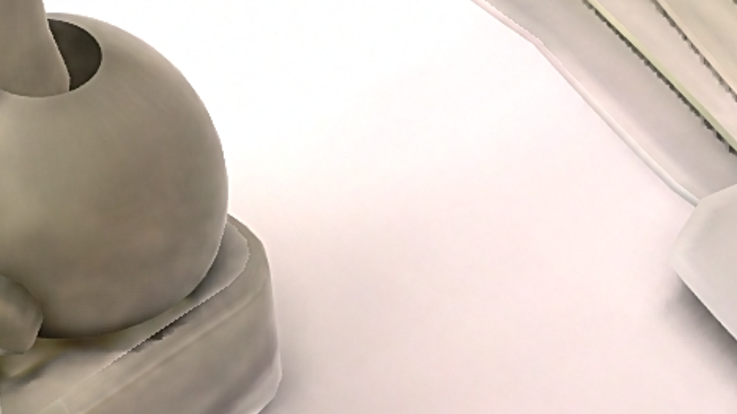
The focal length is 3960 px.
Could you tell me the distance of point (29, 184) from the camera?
3.316 ft

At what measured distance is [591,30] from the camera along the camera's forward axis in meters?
1.19

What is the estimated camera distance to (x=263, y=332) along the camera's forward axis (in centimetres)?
106.4

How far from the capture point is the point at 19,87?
102.1cm

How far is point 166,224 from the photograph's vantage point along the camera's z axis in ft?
3.36

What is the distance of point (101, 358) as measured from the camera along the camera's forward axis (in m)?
1.03

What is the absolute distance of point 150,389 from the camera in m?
1.04

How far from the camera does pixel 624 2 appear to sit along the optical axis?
1.20 m
